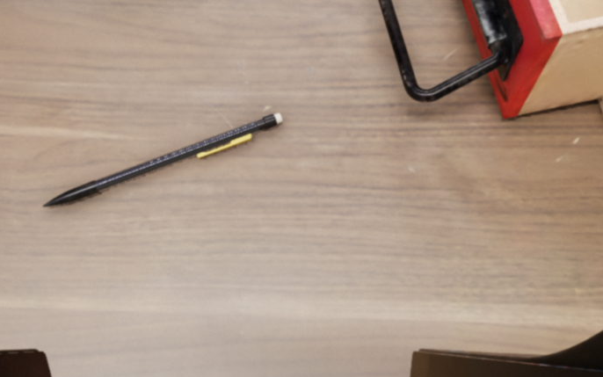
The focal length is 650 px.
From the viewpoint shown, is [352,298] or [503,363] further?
[352,298]

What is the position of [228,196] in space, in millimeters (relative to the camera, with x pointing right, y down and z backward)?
(-44, 5, -389)

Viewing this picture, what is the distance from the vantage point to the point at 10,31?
0.430 meters

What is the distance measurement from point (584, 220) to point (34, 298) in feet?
1.061

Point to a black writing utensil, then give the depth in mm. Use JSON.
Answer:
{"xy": [199, 151], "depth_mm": 393}

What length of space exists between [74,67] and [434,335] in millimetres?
280

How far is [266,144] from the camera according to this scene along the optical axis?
40.2cm

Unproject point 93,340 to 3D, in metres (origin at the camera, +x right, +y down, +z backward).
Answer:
(-0.114, 0.084, -0.358)

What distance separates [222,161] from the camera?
39.8cm

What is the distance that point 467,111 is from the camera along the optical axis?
16.25 inches

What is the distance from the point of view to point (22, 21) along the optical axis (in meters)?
0.433

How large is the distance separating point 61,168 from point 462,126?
0.249 metres

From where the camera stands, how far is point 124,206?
0.386 metres

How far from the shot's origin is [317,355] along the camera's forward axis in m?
0.356

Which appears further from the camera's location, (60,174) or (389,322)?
(60,174)

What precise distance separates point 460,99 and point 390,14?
0.073 meters

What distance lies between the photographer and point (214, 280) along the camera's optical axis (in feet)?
1.216

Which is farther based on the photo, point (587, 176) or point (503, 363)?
point (587, 176)
